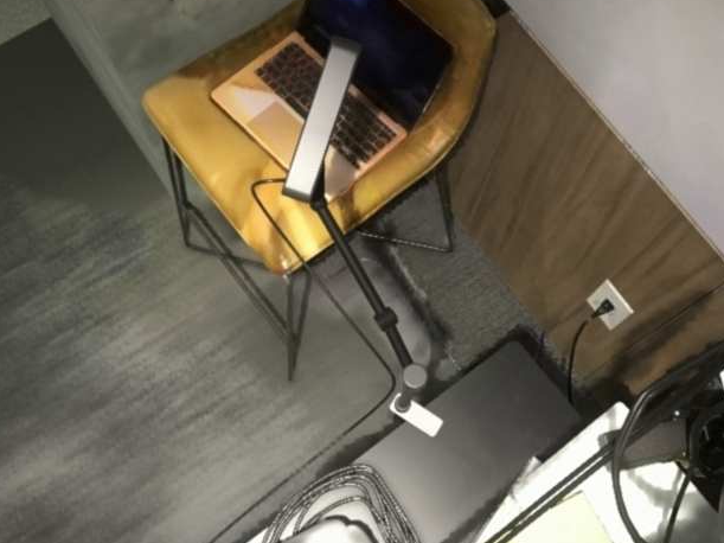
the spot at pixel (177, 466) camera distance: 209 cm
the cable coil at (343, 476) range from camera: 117 cm
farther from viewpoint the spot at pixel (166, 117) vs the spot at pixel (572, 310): The spot at pixel (572, 310)
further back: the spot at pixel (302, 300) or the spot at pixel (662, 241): The spot at pixel (302, 300)
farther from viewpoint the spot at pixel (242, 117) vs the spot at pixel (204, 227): The spot at pixel (204, 227)
